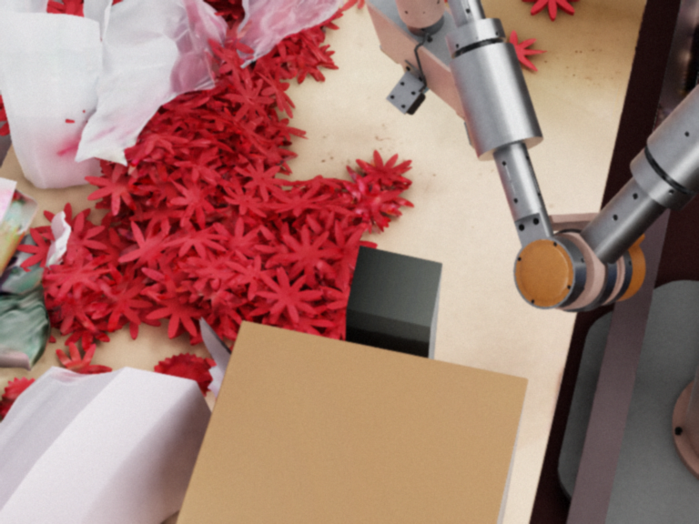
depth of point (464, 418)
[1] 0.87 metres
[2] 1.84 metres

2

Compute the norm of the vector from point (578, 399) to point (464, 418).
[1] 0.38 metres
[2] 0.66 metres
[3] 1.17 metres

3

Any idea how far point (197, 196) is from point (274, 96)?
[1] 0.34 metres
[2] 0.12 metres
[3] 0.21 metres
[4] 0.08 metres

3

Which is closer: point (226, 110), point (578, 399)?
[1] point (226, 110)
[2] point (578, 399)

1

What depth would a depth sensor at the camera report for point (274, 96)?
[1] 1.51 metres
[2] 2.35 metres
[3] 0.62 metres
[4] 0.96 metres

2

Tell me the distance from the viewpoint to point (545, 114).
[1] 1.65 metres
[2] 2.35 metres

2

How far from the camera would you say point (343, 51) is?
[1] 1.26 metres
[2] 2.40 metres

2

